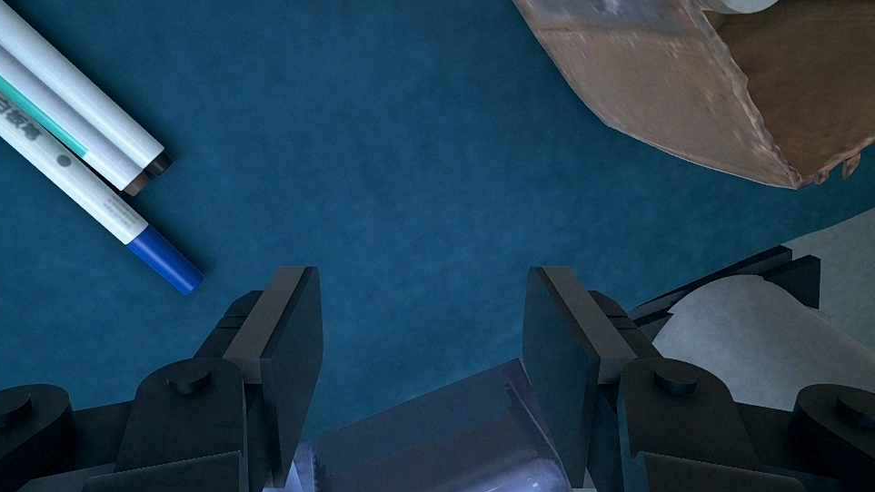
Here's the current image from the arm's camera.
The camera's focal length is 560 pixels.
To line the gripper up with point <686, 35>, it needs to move 9.3 cm right.
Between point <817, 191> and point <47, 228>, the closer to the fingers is point <47, 228>.
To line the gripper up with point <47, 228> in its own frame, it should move 20.2 cm left and 4.4 cm down.
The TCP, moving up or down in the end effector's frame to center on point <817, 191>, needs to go 5.0 cm down.
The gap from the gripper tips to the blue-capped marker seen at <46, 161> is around 26.0 cm.
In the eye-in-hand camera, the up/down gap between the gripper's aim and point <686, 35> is 5.3 cm up.
